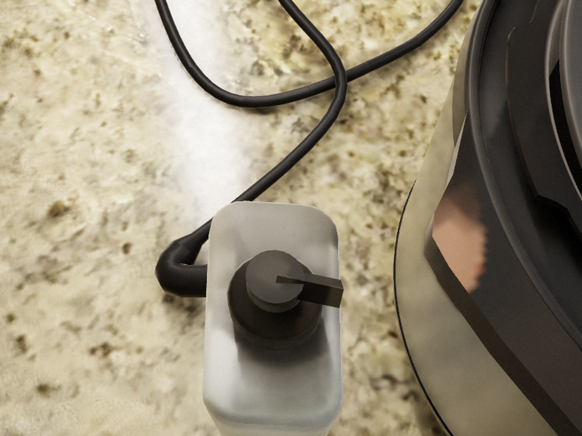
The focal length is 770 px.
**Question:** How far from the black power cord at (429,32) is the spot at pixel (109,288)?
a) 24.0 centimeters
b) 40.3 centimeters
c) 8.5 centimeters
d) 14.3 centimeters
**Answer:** a)

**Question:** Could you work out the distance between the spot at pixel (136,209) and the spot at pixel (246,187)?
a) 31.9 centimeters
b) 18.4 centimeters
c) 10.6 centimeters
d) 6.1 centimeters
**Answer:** d)

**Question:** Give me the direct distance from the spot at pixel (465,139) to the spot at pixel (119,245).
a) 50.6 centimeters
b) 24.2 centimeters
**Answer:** b)

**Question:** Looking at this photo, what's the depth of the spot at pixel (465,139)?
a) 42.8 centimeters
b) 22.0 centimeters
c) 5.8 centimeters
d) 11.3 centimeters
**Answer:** b)

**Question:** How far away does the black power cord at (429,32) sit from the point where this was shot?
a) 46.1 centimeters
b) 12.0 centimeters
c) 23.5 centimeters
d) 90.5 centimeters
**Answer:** a)

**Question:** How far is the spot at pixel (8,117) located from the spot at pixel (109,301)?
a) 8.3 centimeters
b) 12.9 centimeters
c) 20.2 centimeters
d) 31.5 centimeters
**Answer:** b)

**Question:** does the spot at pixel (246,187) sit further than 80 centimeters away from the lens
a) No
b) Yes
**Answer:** a)

